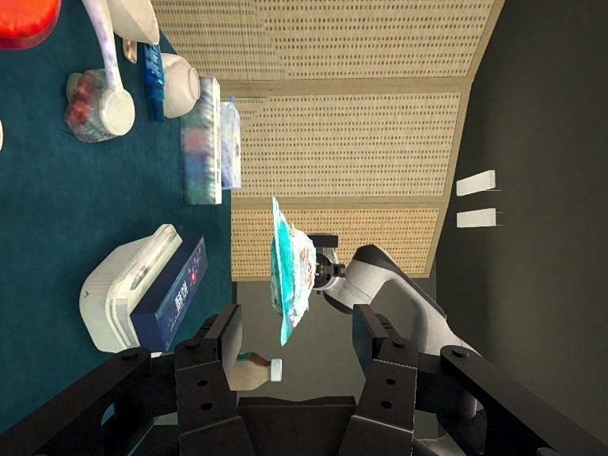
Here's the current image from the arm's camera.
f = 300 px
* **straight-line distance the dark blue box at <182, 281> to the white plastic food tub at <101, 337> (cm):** 10.9
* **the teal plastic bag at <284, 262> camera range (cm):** 37.3
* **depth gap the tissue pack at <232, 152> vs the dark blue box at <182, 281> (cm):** 32.9
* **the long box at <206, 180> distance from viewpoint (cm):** 65.4
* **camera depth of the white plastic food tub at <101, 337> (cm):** 36.1
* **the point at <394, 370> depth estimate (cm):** 8.2
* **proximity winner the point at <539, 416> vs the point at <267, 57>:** point at <539, 416>
